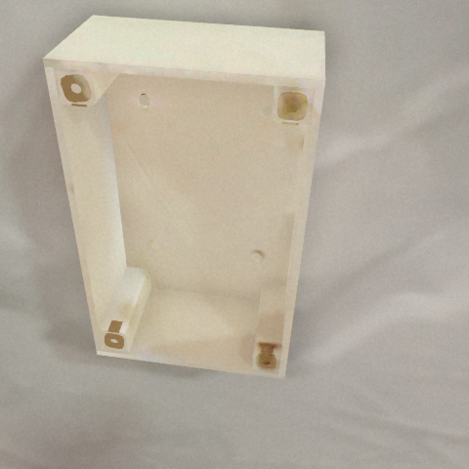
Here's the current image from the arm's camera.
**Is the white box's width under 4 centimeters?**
no

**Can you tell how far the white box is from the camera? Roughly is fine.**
20 centimeters

